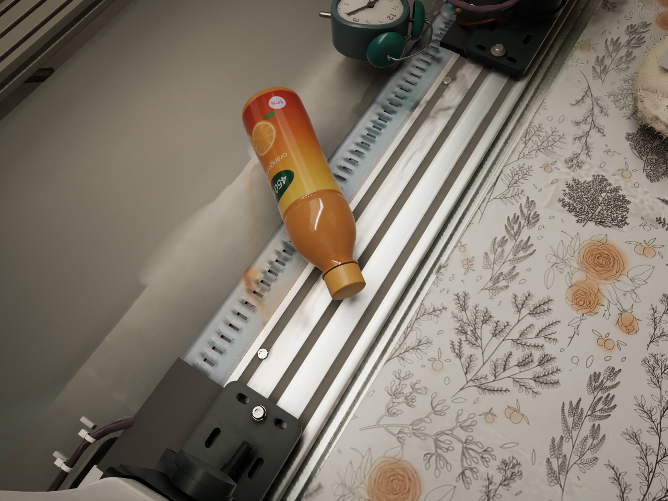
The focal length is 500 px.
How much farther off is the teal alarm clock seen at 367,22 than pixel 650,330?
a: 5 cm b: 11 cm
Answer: b: 11 cm
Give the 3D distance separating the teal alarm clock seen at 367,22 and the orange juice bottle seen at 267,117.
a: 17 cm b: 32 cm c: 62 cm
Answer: a: 17 cm
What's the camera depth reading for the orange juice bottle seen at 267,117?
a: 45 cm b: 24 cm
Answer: a: 45 cm
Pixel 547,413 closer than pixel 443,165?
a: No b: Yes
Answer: b: Yes
